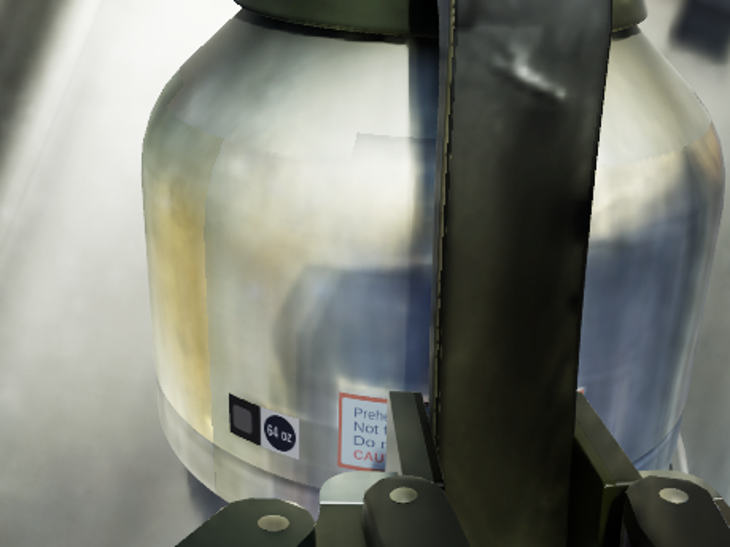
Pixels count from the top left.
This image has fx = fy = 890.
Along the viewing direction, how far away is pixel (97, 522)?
I'd estimate 14.0 inches.

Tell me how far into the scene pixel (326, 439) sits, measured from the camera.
That's 8.2 inches.

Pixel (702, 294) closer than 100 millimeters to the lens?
No

